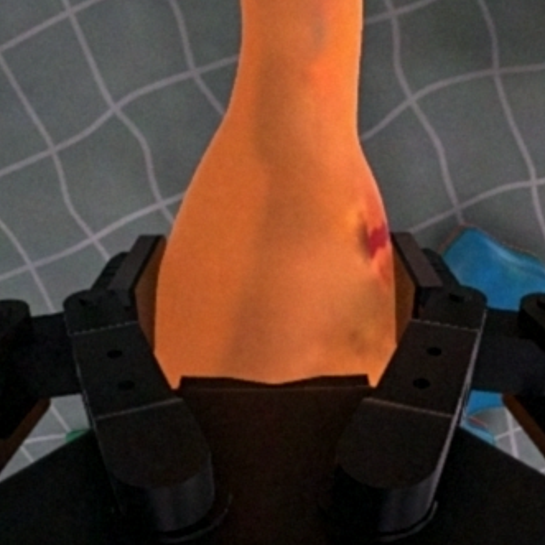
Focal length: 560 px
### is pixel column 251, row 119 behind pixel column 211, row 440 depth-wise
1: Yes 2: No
1: Yes

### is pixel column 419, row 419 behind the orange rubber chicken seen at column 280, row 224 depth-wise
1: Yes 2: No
2: No

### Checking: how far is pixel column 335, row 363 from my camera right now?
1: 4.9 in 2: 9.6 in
1: 4.9 in

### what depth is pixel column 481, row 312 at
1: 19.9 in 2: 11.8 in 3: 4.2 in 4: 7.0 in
3: 4.2 in

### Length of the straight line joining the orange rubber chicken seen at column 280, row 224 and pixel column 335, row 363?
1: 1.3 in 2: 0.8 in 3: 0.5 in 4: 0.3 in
1: 1.3 in

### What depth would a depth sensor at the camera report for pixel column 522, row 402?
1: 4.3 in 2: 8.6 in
1: 4.3 in

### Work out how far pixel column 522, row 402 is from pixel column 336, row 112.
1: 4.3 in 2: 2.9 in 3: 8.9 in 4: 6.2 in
2: 2.9 in

